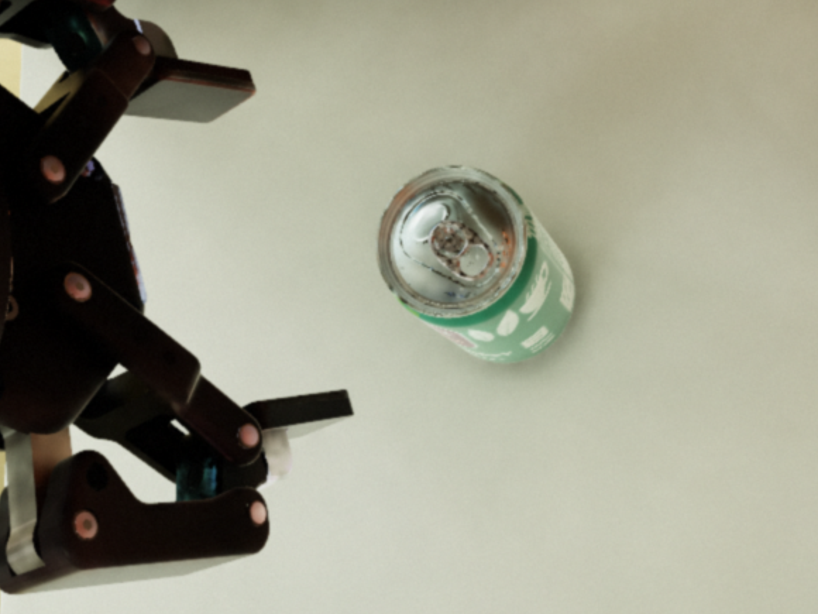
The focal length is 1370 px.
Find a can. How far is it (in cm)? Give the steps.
Pixel: (464, 288)
Opposite edges: (421, 320), (531, 210)
Apparent size = sqrt((531 - 421)**2 + (320 - 210)**2) = 156 px
True size ~ 5.4 cm
Depth = focal length * true size / apparent size = 1370 * 5.4 / 156 = 47.4 cm
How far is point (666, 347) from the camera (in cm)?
54.2
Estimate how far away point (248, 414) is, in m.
0.319
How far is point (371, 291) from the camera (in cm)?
58.4
